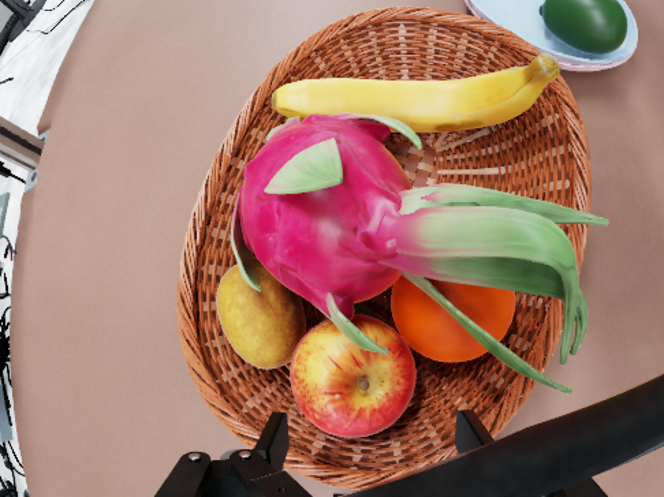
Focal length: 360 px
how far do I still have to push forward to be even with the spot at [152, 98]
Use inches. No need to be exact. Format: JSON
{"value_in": 7}
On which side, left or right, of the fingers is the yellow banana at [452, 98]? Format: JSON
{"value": "right"}
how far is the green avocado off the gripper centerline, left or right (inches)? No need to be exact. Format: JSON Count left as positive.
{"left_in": -7}
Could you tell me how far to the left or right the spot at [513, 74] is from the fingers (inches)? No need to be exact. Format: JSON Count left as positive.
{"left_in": -4}
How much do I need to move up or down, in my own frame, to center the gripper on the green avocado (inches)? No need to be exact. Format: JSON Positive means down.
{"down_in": -11}
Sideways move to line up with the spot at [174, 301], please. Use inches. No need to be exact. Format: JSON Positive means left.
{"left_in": 7}
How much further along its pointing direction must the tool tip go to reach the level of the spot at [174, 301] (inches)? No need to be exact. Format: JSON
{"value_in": 5}
